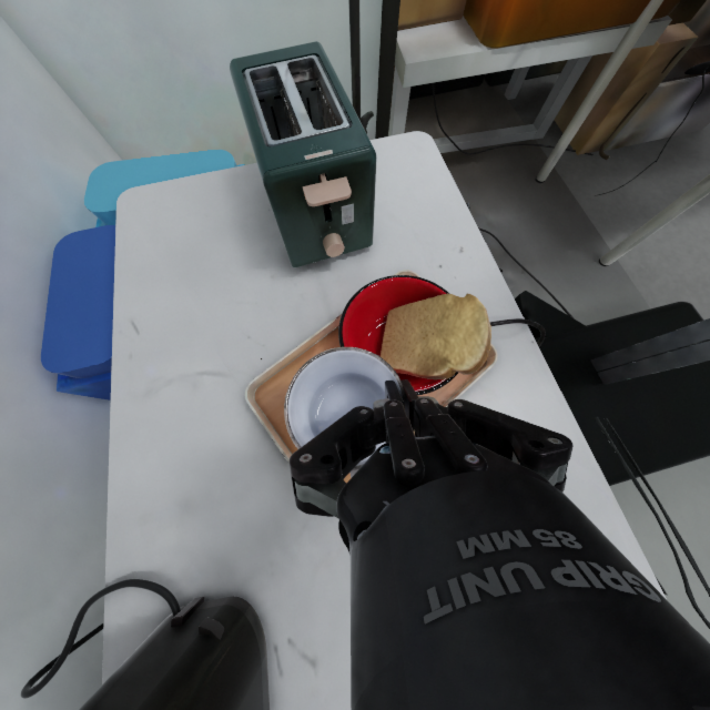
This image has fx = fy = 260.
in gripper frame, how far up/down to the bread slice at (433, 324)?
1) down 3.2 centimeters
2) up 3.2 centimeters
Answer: 2
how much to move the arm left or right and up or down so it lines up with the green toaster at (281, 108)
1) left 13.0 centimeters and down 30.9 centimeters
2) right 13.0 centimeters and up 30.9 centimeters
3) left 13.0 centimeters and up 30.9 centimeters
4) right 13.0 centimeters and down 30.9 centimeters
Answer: 3
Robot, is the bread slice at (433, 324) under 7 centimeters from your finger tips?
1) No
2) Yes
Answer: 1
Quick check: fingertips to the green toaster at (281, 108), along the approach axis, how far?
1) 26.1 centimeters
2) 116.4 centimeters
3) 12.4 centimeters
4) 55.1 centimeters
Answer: 1
